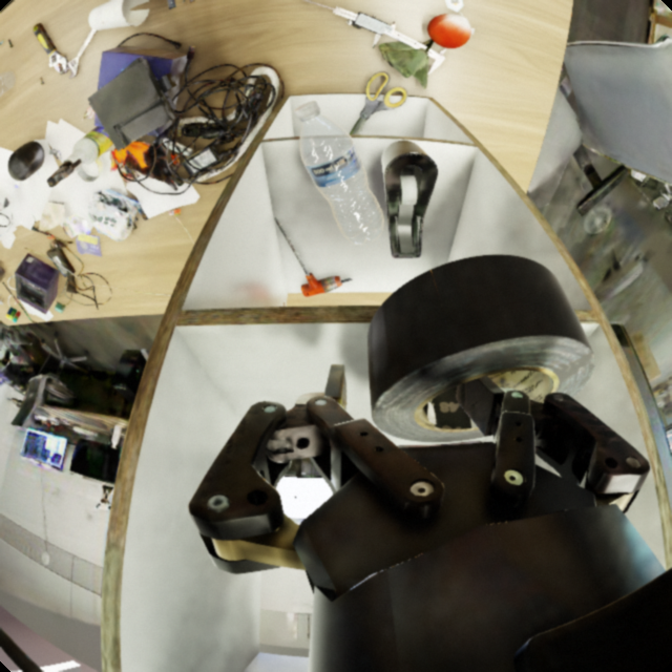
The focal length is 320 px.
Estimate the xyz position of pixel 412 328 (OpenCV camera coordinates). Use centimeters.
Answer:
(3.3, -0.3, 13.8)

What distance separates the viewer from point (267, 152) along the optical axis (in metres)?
0.370

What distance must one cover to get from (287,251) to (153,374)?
38.8 centimetres

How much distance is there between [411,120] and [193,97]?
1.558ft

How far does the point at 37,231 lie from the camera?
734 mm

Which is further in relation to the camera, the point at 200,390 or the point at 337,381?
the point at 200,390

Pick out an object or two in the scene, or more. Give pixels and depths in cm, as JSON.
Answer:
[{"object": "black tape dispenser", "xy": [404, 210], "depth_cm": 39.2}, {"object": "scissors", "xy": [376, 105], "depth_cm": 53.8}, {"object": "black duct tape roll", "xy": [413, 341], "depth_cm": 13.4}, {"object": "black box", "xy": [138, 112], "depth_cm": 44.3}, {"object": "clear plastic bottle", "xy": [340, 182], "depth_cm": 34.5}]

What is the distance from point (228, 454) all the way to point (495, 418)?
4.23 inches

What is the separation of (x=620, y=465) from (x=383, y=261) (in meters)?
0.494

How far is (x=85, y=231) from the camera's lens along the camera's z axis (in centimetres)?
77.6

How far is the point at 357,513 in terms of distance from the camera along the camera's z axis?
6.9cm

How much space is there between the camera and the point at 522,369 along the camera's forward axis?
0.413ft

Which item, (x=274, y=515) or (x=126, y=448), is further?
(x=126, y=448)

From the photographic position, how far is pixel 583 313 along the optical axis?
0.593 feet

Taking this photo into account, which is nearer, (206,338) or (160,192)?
(206,338)

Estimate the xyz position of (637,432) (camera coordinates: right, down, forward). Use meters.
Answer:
(0.187, 0.060, 0.131)

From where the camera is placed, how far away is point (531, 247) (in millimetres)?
263

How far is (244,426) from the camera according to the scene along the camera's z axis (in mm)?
101
